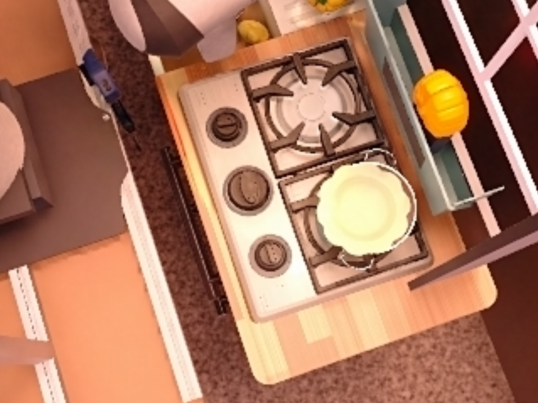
The true width of the pale yellow scalloped plate located at x=361, y=201 is 4 inches.
Of the pale yellow scalloped plate located at x=361, y=201 and the black bar located at x=194, y=233, the one nearer the lens is the pale yellow scalloped plate.
